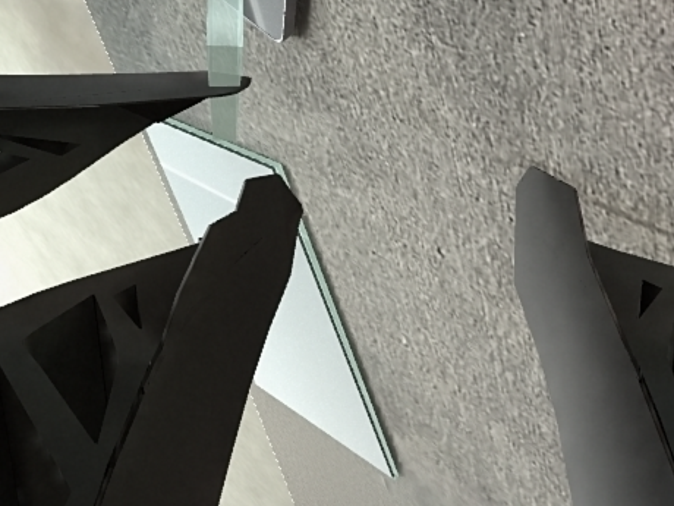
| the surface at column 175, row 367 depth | 88mm |
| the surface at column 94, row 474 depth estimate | 72mm |
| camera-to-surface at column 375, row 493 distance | 1165mm |
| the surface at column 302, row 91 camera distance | 777mm |
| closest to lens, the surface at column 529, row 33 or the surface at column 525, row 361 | the surface at column 529, row 33 |
